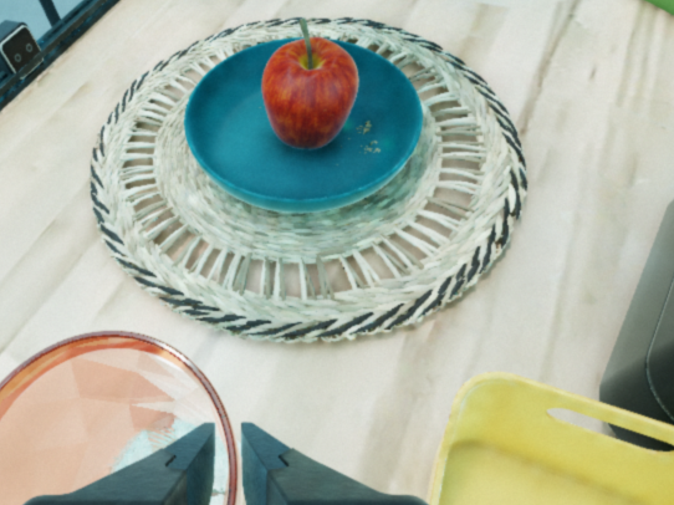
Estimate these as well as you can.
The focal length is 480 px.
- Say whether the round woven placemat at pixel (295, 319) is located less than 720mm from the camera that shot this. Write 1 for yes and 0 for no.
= 1
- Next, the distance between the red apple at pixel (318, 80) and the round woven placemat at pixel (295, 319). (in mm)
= 172
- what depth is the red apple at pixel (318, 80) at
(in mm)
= 350
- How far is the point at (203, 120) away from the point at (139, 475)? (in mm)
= 371
